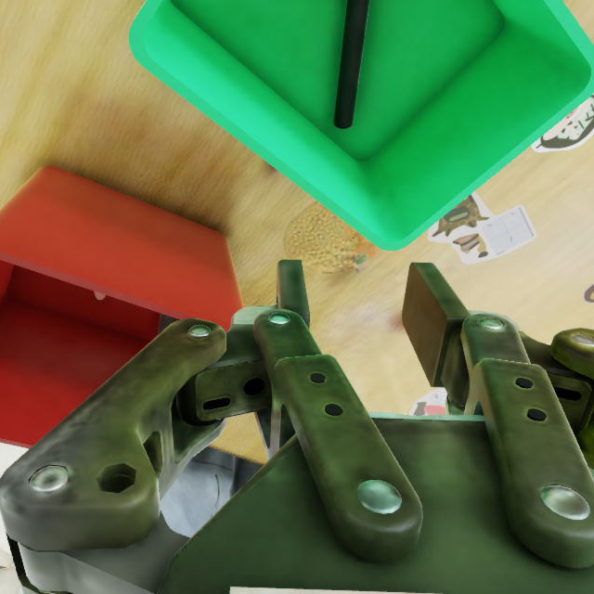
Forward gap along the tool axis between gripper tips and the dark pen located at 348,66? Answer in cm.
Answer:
11.3 cm.
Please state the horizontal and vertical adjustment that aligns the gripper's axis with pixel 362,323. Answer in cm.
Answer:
Right: 4.1 cm, down: 11.1 cm.
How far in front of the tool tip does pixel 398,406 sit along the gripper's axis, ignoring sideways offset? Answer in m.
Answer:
0.199 m.
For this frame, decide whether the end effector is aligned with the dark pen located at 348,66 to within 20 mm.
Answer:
No.
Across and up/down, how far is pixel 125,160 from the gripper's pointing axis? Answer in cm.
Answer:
Left: 10.3 cm, up: 1.1 cm.
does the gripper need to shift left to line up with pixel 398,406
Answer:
No.
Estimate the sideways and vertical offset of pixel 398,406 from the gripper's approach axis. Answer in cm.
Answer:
Right: 8.4 cm, down: 20.6 cm.
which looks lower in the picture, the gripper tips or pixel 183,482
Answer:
Pixel 183,482.
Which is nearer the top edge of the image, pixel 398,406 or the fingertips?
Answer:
The fingertips.
